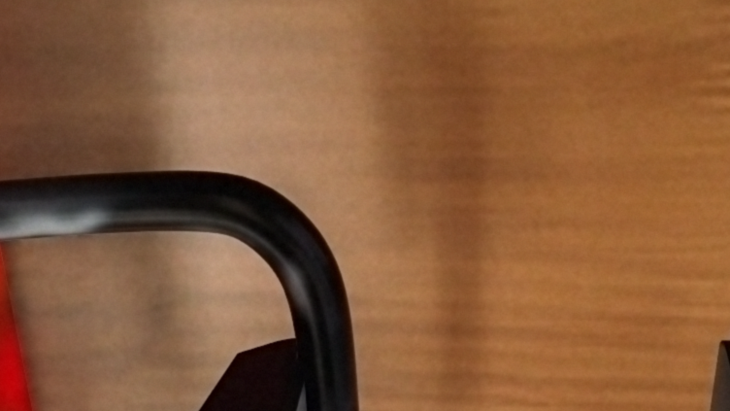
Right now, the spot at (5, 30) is 92 millimetres from the gripper tips.
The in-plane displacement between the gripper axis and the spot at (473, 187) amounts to 7 millimetres to the left and 11 millimetres up.
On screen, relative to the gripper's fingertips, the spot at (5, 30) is higher.
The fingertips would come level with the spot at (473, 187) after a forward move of 33 millimetres.
